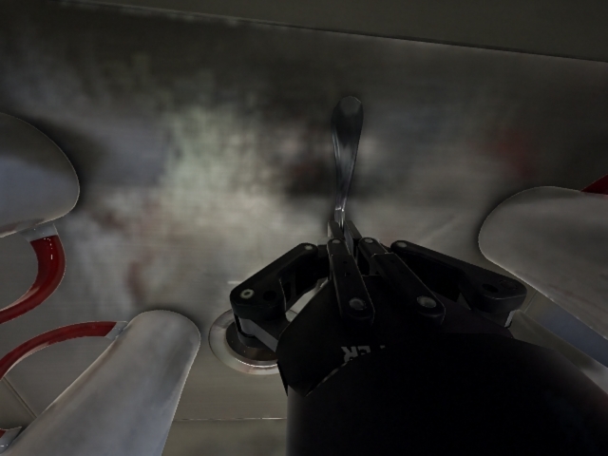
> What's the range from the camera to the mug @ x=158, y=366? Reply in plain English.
The range from the camera to the mug @ x=158, y=366 is 161 mm.
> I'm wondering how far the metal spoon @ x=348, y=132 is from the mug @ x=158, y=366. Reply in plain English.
Between the mug @ x=158, y=366 and the metal spoon @ x=348, y=132, the distance is 232 mm.
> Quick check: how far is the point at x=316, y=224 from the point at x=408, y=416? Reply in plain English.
The distance separating the point at x=316, y=224 and the point at x=408, y=416 is roughly 146 mm.
